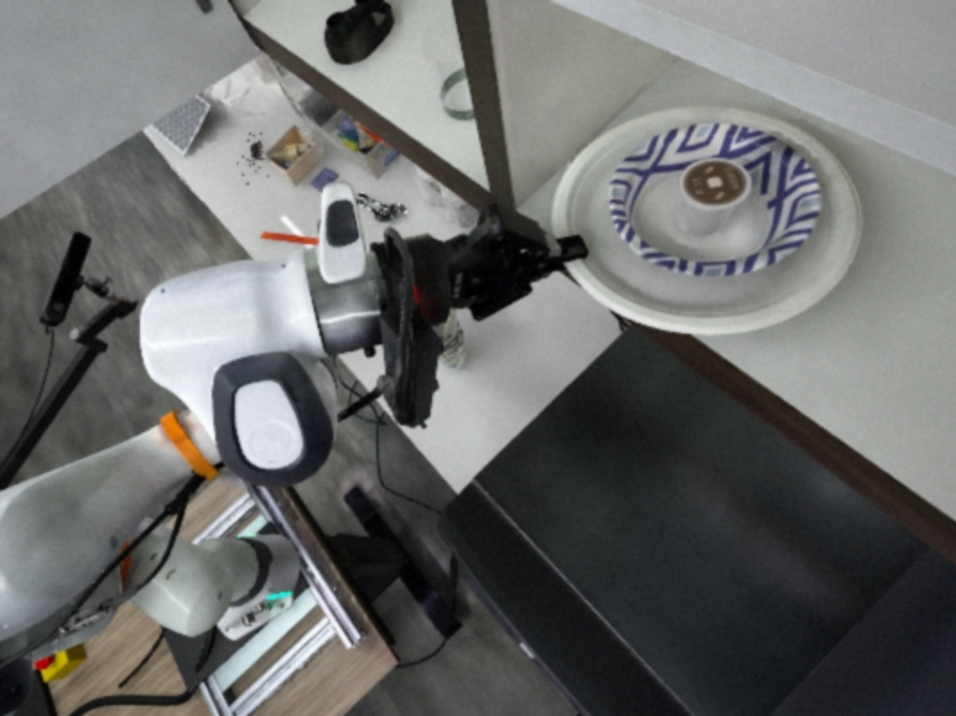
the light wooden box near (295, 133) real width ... 15cm
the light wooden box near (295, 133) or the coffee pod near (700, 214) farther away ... the light wooden box
